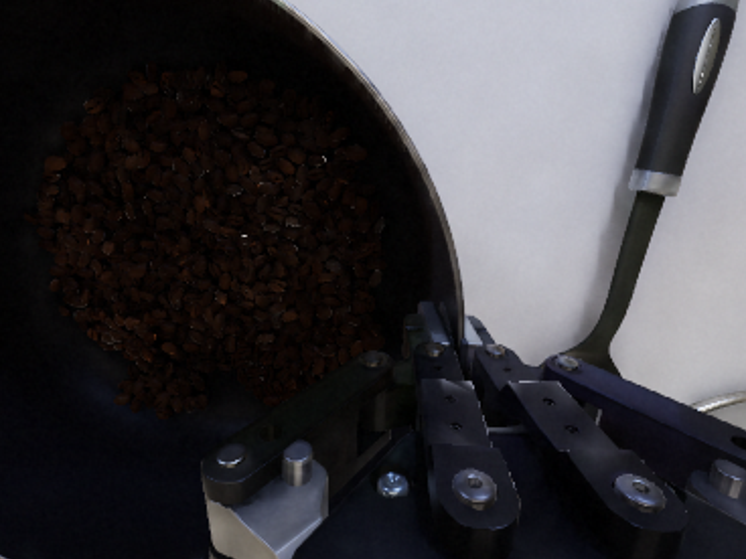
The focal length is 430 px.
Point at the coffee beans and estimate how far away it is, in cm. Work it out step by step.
Pixel: (165, 395)
Opposite edges: (128, 368), (204, 409)
Span in pixels = sqrt((204 - 128)^2 + (409 - 368)^2) = 86 px
Real span ≈ 5.3 cm
Distance from the camera = focal length * real span / span in pixels = 430 * 5.3 / 86 = 26.5 cm
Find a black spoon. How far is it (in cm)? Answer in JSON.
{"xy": [700, 59], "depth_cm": 22.0}
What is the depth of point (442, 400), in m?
0.094
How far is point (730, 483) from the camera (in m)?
0.083
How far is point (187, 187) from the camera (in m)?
0.225
